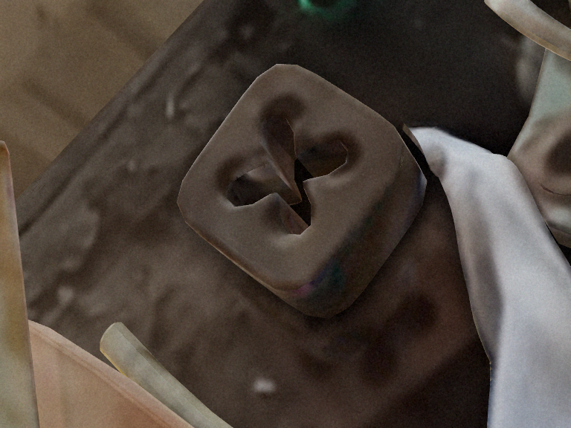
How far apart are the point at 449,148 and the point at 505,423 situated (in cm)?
7.2

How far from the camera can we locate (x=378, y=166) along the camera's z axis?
25.2cm

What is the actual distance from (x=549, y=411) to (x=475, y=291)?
0.031m

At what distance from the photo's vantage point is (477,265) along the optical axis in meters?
0.238

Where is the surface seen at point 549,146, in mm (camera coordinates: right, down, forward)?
(57, -15, 247)

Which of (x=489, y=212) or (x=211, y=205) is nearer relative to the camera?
(x=489, y=212)

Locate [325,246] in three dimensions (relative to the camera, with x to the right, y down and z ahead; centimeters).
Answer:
(0.9, 0.7, 25.1)

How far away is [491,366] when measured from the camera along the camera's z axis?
0.744 ft

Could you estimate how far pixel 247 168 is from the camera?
26.6 cm

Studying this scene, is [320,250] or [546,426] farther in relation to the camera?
[320,250]

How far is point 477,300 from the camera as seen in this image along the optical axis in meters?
0.235

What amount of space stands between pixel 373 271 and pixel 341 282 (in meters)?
0.012

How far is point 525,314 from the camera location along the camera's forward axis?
0.227 meters

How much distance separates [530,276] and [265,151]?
0.231 feet

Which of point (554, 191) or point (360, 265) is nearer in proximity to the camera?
point (554, 191)

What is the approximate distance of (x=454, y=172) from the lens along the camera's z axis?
25.4 centimetres

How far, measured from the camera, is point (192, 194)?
270mm
